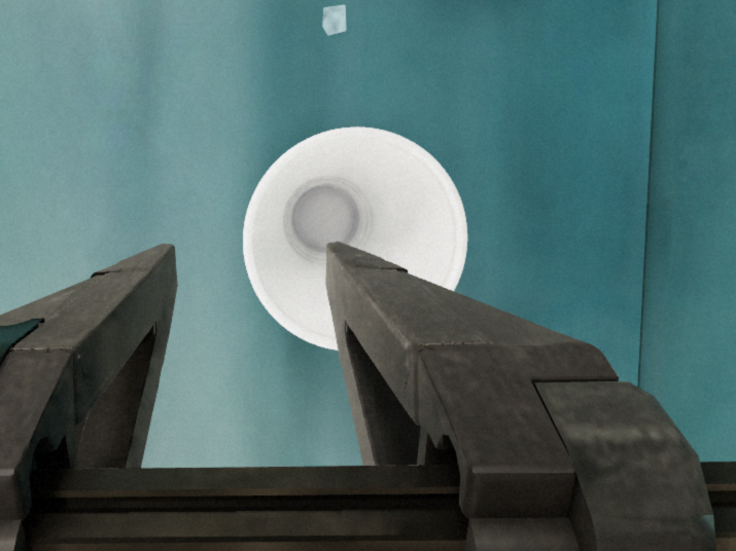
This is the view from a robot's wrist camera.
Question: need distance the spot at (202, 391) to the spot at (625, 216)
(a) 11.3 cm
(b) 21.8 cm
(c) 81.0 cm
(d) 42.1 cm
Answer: b

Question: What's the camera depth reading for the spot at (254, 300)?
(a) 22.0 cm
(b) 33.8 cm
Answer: b

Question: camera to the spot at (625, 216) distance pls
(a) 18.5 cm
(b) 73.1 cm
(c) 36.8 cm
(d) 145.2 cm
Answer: c

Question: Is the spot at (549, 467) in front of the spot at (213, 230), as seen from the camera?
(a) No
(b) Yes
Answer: b

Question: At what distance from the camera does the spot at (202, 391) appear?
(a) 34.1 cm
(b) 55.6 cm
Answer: a

